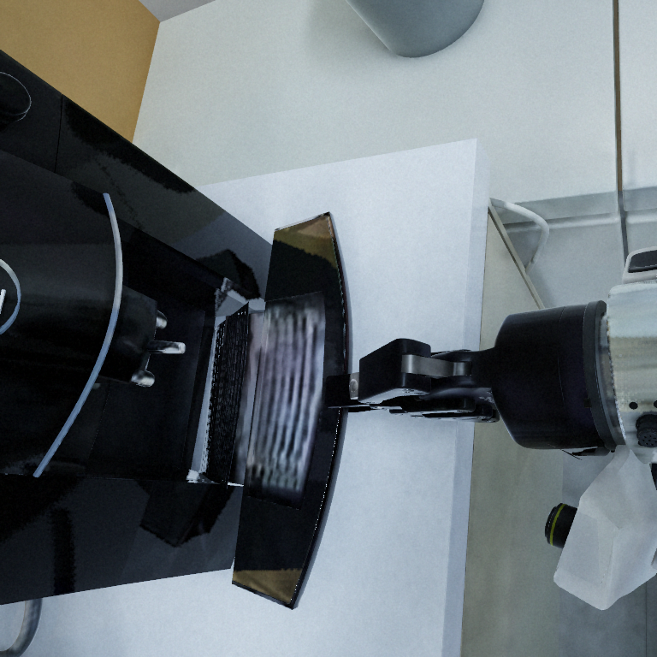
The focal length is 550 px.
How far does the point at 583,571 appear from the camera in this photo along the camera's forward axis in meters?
0.215

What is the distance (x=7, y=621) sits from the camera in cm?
55.4

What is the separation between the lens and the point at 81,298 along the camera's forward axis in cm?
27.7

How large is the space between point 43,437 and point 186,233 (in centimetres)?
17.3

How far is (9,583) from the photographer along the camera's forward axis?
10.94 inches

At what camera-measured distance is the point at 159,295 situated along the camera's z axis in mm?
456

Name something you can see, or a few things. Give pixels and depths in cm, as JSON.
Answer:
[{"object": "slatted grate", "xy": [239, 314], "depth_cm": 45.0}]

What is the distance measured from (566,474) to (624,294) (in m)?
0.975

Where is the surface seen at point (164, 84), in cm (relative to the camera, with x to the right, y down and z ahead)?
(-27.0, -40.3, 90.6)

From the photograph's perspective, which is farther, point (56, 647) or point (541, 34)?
point (541, 34)

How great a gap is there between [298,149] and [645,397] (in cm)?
57.9

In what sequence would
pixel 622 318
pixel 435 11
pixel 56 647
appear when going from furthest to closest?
1. pixel 435 11
2. pixel 56 647
3. pixel 622 318

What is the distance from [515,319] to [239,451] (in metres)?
0.241

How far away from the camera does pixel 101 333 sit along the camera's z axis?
28.7 centimetres

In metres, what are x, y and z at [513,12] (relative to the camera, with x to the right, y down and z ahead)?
(0.208, -0.355, 0.617)

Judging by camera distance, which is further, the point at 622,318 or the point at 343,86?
the point at 343,86

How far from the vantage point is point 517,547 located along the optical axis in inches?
24.75

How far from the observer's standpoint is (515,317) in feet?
0.968
